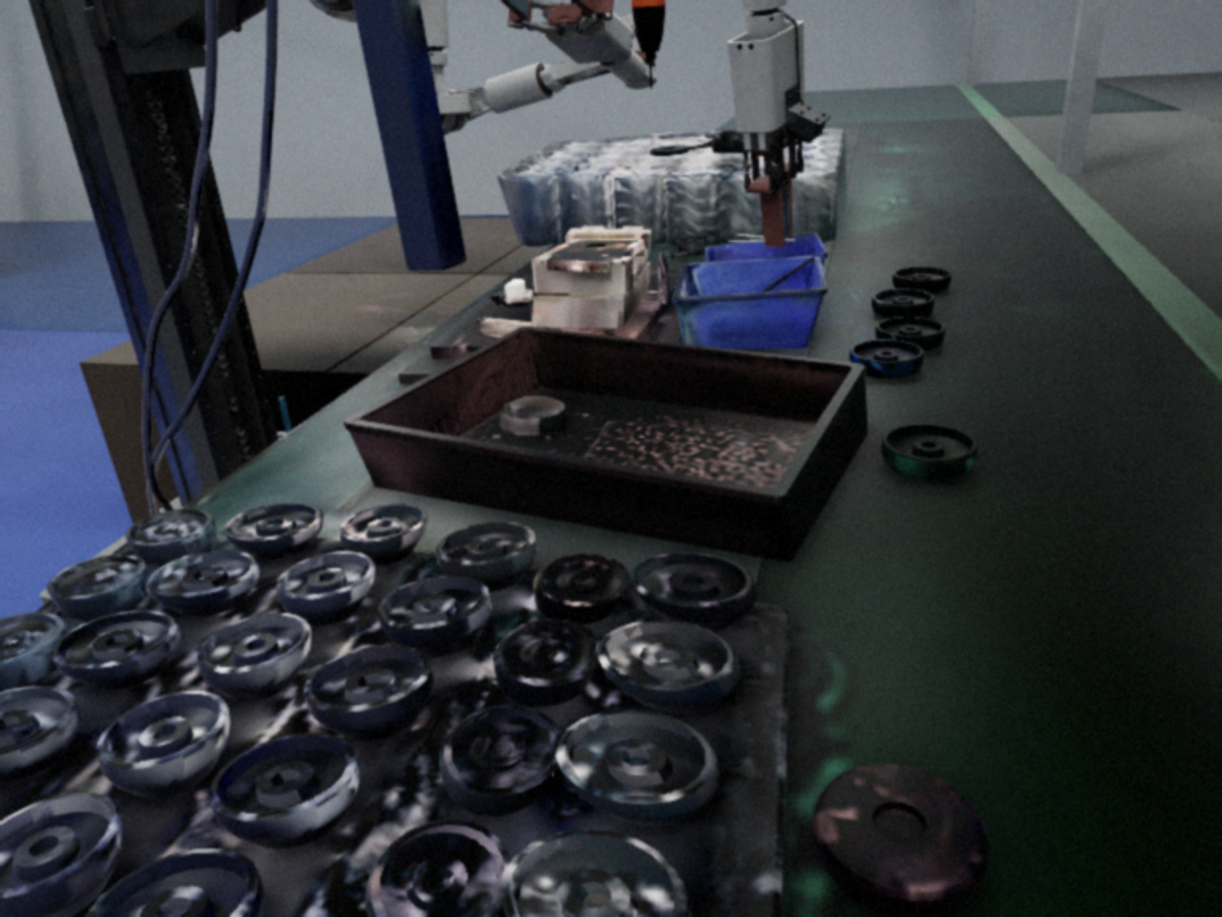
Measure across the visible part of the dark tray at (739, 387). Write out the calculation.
Physical span: about 34.9 cm
Edge pixels: (361, 411), (849, 465)
Span in pixels = sqrt((849 - 361)^2 + (465 - 411)^2) = 491 px
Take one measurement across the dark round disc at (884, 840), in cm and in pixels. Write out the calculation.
Physical span: about 6.3 cm
Edge pixels: (813, 840), (989, 840)
Span in pixels = 989 - 813 = 176 px
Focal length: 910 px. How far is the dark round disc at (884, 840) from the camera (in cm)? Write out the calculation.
Distance = focal length * physical span / span in pixels = 910 * 6.3 / 176 = 32.6 cm
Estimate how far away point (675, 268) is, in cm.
121.9
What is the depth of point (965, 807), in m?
0.347
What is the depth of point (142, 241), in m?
1.186
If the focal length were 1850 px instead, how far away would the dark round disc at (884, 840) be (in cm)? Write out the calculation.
Distance = focal length * physical span / span in pixels = 1850 * 6.3 / 176 = 66.2 cm
